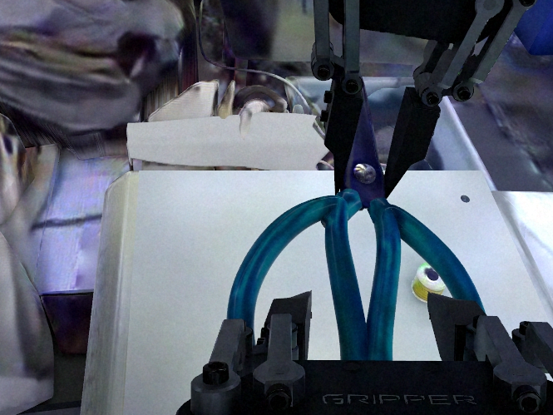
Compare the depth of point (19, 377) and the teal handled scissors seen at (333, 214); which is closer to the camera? teal handled scissors seen at (333, 214)
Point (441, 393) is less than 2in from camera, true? Nope
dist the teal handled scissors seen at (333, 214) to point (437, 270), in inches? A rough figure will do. 2
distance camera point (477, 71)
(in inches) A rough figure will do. 8
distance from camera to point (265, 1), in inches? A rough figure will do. 46
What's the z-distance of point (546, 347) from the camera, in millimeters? 127
